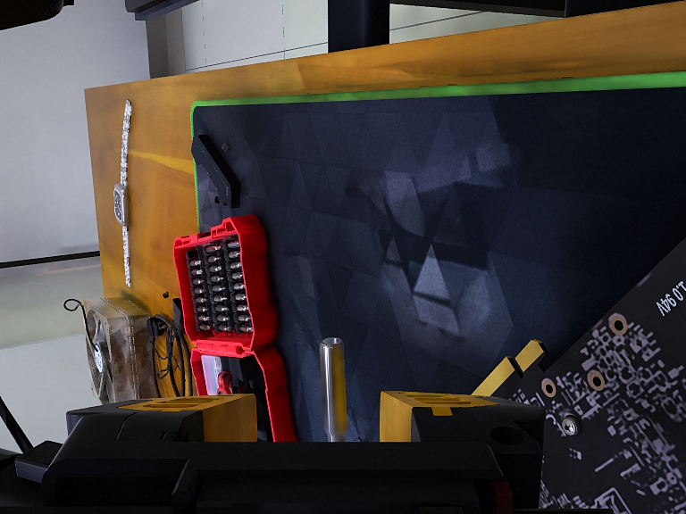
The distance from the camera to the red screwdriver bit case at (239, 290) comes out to 49.4 cm.
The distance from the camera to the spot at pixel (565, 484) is 21.6 cm.
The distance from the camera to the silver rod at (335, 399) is 18.9 cm.
